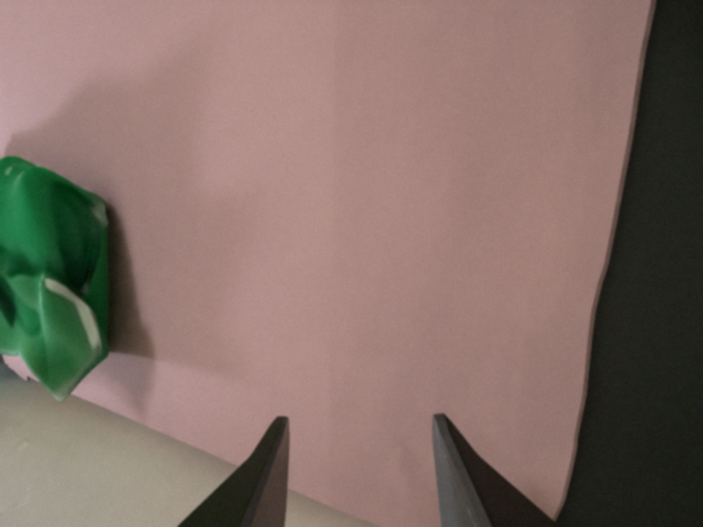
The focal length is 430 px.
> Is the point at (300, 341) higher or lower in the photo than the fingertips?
higher
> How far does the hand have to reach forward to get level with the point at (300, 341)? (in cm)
15.8 cm
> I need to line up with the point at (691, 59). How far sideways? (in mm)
right: 151 mm
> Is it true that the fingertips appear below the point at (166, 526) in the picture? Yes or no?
no
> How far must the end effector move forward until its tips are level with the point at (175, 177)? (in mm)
193 mm
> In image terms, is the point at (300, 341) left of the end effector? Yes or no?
yes
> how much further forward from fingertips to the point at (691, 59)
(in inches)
2.2 in
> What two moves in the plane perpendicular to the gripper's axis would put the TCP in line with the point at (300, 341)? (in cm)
left: 4.3 cm; down: 1.5 cm
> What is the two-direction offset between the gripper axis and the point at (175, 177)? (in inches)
left: 5.7 in; up: 4.3 in
